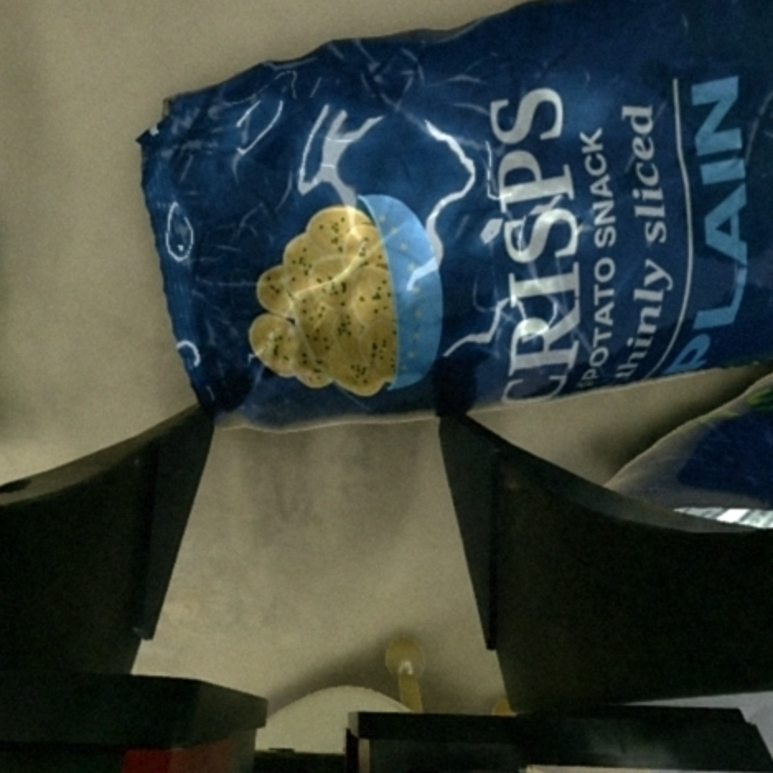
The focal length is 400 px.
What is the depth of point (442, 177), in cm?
10.1
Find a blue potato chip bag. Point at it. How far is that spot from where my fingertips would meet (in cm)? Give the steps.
Where the fingertips would meet: pixel (327, 401), depth ≈ 14.1 cm
Blue potato chip bag: pixel (633, 243), depth ≈ 9.9 cm
Forward = object depth − fingertip depth = 9.9 − 14.1 = -4.2 cm
Right of the fingertips ≈ 7.7 cm
Down from the fingertips ≈ -4.6 cm
Total distance = √(forward² + right² + down²) = √((-4.2)² + 7.7² + (-4.6)²) = 9.9 cm
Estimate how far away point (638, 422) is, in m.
0.165
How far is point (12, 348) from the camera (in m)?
0.147
